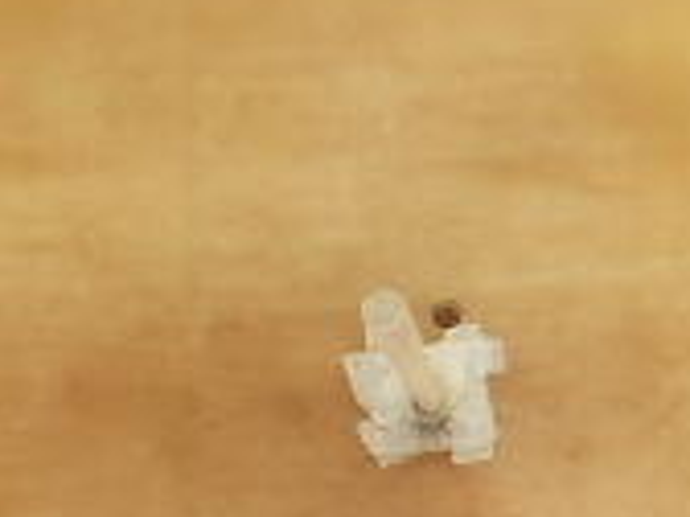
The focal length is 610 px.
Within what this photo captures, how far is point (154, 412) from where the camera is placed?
200 millimetres

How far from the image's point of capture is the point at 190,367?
0.657 feet

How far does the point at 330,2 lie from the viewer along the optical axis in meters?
0.210

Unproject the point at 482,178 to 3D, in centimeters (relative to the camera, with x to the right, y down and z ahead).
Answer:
(4.8, -2.6, 19.1)

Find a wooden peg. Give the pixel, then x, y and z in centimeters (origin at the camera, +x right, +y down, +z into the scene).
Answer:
(453, 395), at (3.6, 4.2, 17.9)

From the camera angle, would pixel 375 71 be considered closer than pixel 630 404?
No

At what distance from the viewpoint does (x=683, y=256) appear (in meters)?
0.174

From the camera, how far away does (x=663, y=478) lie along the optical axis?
0.544ft

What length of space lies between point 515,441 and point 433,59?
0.413ft

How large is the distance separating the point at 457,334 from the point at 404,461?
0.137 feet

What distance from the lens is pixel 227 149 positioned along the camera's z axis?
209 millimetres

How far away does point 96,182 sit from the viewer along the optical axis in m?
0.216

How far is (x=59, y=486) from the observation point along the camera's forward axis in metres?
0.202

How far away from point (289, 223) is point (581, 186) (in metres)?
0.094

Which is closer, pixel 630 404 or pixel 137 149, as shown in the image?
pixel 630 404

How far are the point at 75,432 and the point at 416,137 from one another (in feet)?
0.458

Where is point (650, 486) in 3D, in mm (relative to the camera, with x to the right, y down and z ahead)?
(95, 69, 166)
